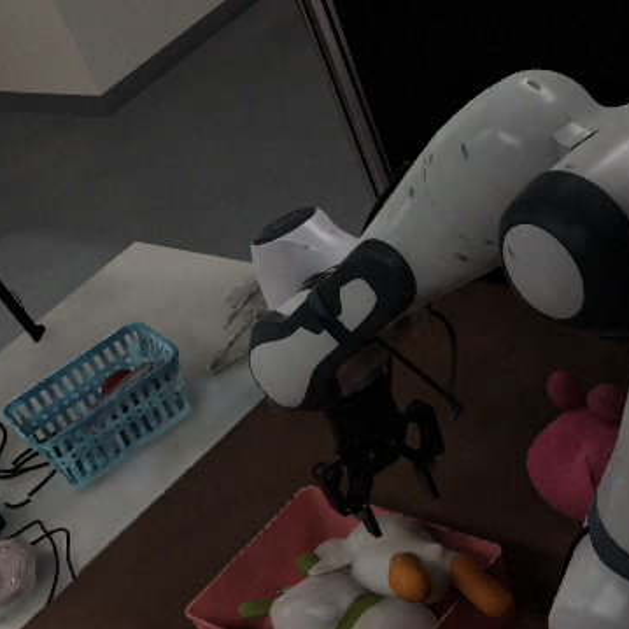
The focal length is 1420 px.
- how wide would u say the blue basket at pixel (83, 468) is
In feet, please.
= 0.9
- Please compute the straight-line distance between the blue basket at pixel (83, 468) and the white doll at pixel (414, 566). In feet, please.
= 2.9
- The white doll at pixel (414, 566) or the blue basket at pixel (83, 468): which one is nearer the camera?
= white doll
